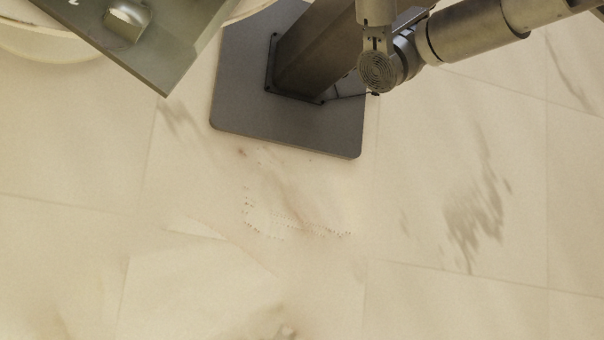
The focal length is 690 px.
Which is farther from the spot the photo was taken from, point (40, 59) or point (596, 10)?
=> point (40, 59)
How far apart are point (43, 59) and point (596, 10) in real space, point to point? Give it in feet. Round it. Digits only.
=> 5
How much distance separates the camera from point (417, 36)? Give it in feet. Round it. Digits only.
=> 3
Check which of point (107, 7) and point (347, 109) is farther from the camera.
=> point (347, 109)
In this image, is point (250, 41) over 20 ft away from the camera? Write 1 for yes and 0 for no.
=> 0
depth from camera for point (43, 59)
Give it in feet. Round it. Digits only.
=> 6
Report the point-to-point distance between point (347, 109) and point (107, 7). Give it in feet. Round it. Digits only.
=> 4
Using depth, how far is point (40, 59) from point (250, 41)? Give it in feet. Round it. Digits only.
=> 2
